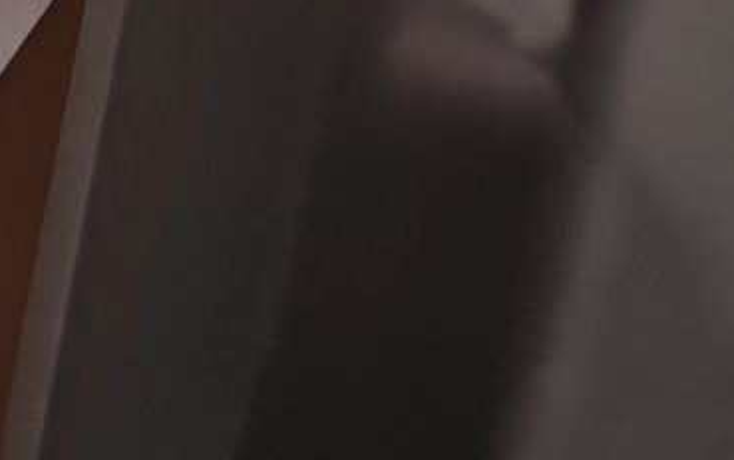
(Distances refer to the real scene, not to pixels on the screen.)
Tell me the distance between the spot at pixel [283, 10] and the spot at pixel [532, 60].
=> 1.4 cm
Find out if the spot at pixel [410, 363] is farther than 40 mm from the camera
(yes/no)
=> yes
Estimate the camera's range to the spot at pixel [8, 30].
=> 11.2 cm
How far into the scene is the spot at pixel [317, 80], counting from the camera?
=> 8.5 cm
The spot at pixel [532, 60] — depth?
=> 9.0 cm
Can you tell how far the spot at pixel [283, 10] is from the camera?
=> 8.5 cm
